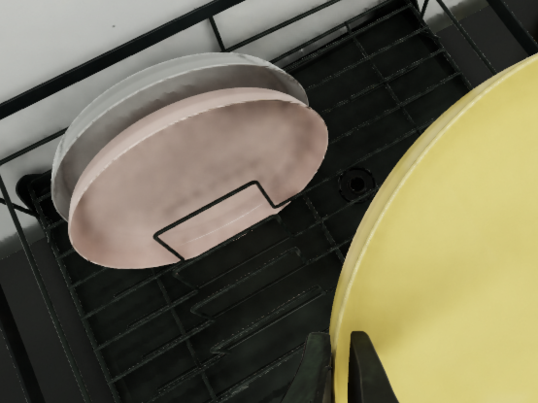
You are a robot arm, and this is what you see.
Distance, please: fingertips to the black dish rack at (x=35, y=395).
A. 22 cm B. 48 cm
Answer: A
